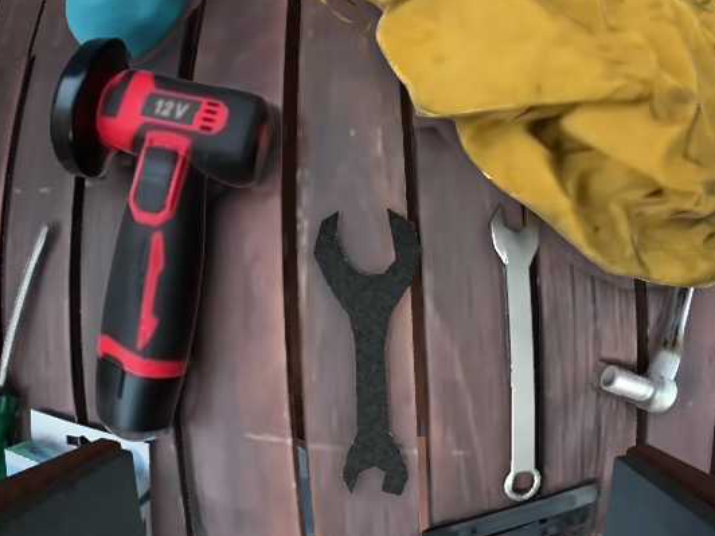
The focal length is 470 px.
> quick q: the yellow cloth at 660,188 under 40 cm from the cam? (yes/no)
Yes
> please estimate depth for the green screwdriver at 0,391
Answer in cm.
Its depth is about 24.9 cm.
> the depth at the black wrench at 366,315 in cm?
It's about 25.9 cm away.
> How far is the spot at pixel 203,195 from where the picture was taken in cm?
The depth is 25.1 cm.
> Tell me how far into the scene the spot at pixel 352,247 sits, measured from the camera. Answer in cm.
It's about 26.5 cm away.
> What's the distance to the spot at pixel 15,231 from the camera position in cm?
27.3 cm from the camera.
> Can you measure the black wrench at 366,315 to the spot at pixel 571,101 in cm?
Close to 15.7 cm.
